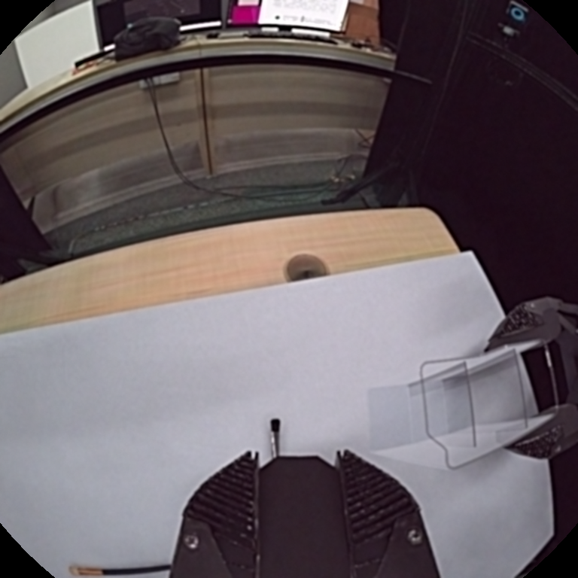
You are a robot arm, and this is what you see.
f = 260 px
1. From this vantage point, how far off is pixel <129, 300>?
Approximately 24.1 cm
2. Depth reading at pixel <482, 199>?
Approximately 92.7 cm
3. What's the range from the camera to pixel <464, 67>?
Approximately 53.1 cm
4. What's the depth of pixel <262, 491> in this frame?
Approximately 7.3 cm
